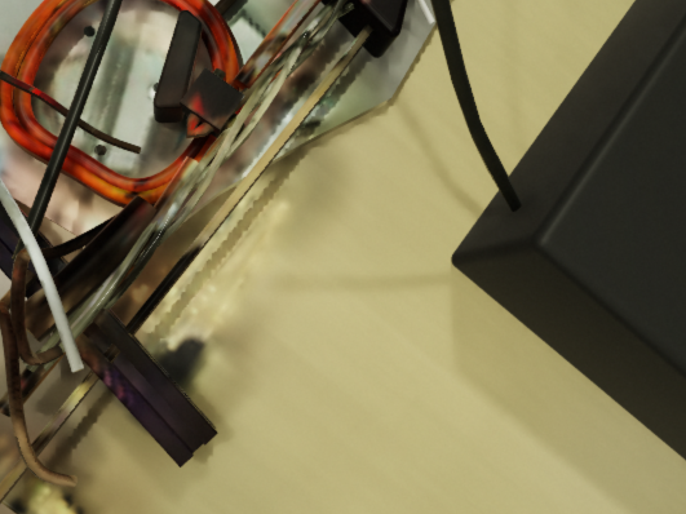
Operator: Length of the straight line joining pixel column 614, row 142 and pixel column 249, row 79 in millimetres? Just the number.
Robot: 157
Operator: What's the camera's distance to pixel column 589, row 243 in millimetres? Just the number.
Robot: 261
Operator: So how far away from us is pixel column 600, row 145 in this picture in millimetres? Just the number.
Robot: 270
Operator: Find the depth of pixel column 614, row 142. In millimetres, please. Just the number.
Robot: 269
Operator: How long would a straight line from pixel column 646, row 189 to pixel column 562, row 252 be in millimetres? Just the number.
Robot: 49
